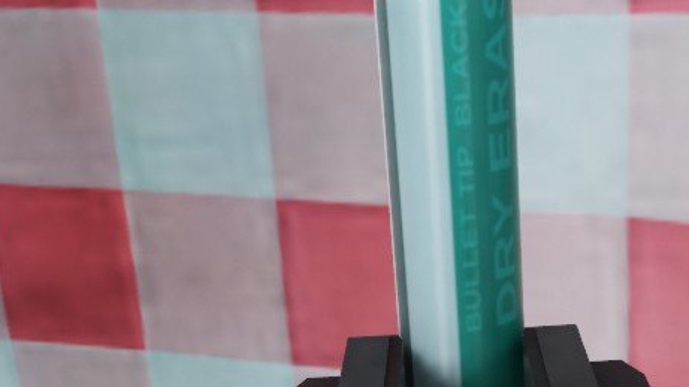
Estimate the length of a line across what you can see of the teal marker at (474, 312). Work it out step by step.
Physical size ~ 1.5 cm
Endpoints: (397, 316), (523, 310)
Size in pixels = sqrt((523 - 397)**2 + (316 - 310)**2) = 126 px
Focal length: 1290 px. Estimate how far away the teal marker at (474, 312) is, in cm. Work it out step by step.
Depth = focal length * physical size / size in pixels = 1290 * 1.5 / 126 = 15.4 cm
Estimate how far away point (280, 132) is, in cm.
28.6
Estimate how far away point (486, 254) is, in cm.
14.4
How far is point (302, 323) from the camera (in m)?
0.30
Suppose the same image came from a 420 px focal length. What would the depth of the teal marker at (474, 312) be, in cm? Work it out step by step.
Depth = focal length * physical size / size in pixels = 420 * 1.5 / 126 = 5.0 cm
